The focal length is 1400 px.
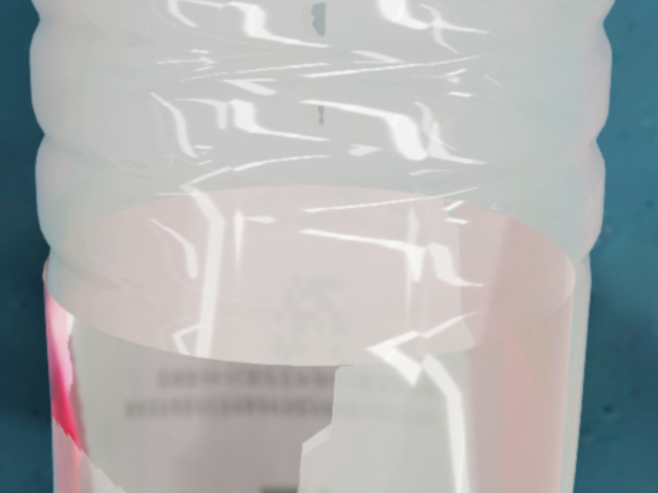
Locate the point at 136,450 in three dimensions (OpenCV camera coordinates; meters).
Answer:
(-0.020, 0.021, 0.144)

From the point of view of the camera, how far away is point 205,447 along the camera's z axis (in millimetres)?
140

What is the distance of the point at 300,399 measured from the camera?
136 millimetres

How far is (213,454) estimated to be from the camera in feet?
0.459

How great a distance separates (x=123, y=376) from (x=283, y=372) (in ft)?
0.059

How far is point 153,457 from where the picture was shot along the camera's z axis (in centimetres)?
14.3

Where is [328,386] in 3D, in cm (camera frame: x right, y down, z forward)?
(0.0, 1.4, 13.6)

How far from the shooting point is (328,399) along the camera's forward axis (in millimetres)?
137

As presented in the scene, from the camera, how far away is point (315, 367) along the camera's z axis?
0.135 meters

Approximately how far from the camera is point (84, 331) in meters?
0.146

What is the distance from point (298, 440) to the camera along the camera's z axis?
0.138 meters

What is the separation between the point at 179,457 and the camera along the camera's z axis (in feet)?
0.465

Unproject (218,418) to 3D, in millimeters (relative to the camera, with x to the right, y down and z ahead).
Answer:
(-11, 17, 139)

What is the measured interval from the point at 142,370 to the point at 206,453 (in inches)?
0.42
